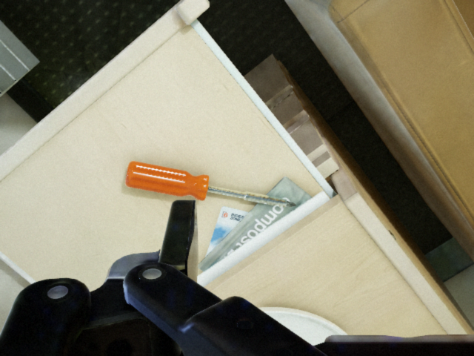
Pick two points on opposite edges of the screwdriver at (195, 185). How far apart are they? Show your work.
Real size ≈ 18.7 cm
Edges: (126, 173), (295, 204)
Size in the image = √((295 - 126)² + (204 - 173)²) = 172 px
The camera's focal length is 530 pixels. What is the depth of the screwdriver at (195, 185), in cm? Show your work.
Depth = focal length × real size / size in the image = 530 × 18.7 / 172 = 57.6 cm
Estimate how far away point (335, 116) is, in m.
1.308
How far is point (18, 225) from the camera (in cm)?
59.5
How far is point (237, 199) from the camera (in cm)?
59.5
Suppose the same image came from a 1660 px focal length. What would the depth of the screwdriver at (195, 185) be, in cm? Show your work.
Depth = focal length × real size / size in the image = 1660 × 18.7 / 172 = 180.5 cm
